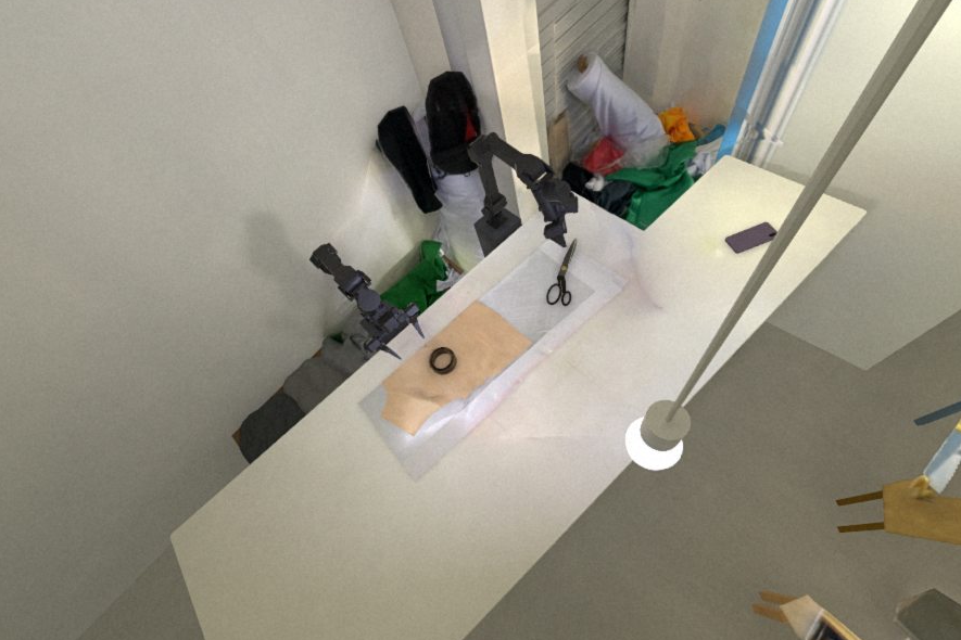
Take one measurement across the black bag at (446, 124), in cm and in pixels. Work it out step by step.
Actual size ~ 23.6 cm
Endpoints: (427, 126), (479, 121)
Size in pixels = sqrt((479 - 427)**2 + (126 - 121)**2) = 52 px
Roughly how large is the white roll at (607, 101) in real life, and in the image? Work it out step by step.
Actual size ~ 59.3 cm
Endpoints: (574, 66), (644, 140)
Size in pixels = sqrt((644 - 574)**2 + (140 - 66)**2) = 102 px
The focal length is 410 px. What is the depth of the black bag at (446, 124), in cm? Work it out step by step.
Depth = focal length * actual size / size in pixels = 410 * 23.6 / 52 = 186.1 cm
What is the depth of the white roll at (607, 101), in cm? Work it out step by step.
Depth = focal length * actual size / size in pixels = 410 * 59.3 / 102 = 238.4 cm
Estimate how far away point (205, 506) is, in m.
1.430
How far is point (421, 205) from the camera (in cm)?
232.9
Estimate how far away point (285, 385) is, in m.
2.406
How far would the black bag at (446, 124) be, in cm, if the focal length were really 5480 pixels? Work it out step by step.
Depth = focal length * actual size / size in pixels = 5480 * 23.6 / 52 = 2487.1 cm
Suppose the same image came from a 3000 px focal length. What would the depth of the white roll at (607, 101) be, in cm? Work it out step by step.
Depth = focal length * actual size / size in pixels = 3000 * 59.3 / 102 = 1744.1 cm
